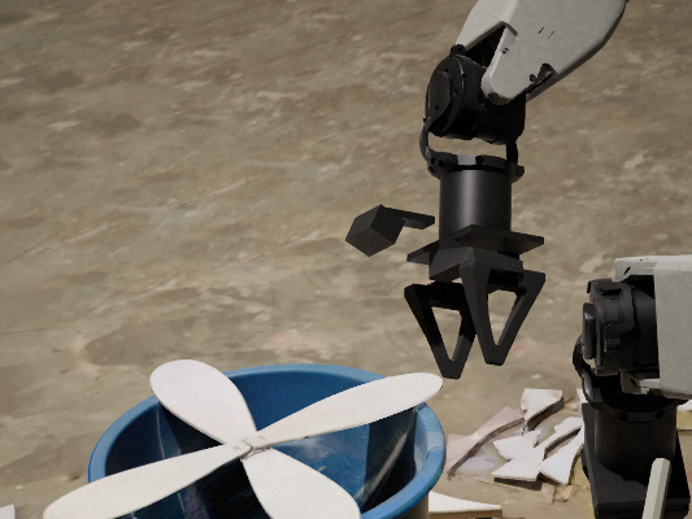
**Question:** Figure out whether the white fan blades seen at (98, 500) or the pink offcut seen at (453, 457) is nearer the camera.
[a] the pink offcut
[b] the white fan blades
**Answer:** b

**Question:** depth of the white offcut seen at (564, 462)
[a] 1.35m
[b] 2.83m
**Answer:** b

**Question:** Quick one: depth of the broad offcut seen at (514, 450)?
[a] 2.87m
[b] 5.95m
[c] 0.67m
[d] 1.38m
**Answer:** a

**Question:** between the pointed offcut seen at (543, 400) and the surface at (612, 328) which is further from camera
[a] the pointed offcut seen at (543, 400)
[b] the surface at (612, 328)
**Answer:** a

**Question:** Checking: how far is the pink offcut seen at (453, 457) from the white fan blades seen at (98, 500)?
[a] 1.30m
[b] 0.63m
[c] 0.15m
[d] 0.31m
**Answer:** b

